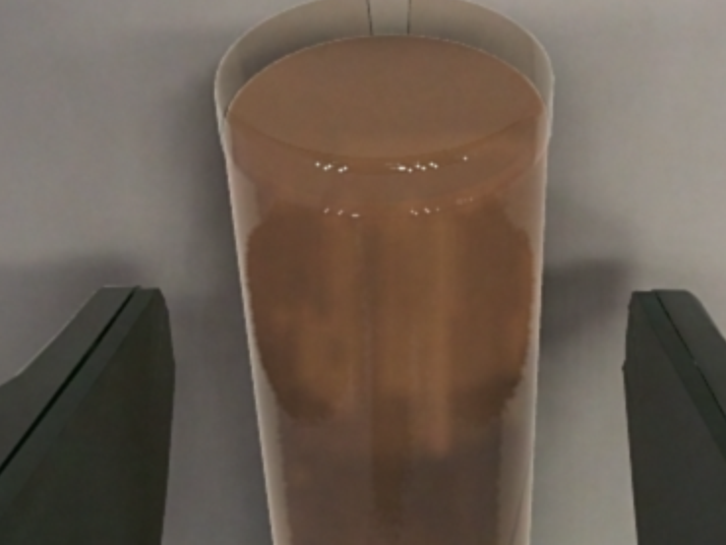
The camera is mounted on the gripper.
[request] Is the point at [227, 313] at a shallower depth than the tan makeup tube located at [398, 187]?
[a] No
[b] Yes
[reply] [a]
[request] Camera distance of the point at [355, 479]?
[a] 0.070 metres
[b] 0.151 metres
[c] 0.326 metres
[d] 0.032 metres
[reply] [b]
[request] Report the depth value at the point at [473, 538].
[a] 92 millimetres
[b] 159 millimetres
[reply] [b]
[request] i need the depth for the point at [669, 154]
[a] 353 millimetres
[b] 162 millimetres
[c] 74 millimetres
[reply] [b]
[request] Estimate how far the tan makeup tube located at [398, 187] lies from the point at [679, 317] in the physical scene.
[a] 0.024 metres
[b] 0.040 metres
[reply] [b]
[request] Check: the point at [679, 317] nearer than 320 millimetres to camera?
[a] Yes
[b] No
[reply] [a]
